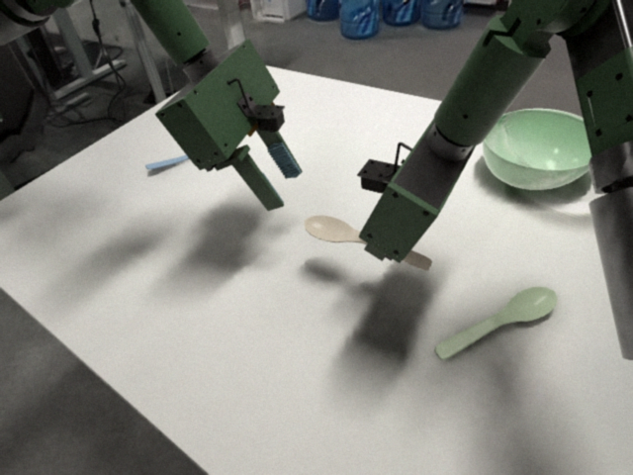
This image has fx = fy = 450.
The camera sees the beige spoon at (318, 225) at a depth of 21.0 inches.
The distance of pixel (223, 230) from the beige spoon at (318, 225) is about 6.9 inches.
Checking pixel (613, 98) against the green spoon at (540, 300), the one with less depth is pixel (613, 98).
The estimated depth of pixel (126, 330) from the camera is 21.0 inches.
From the viewpoint of this photo, pixel (328, 115) is 33.0 inches away.
Given pixel (94, 371) and pixel (436, 135), the farther one from the lens is pixel (94, 371).
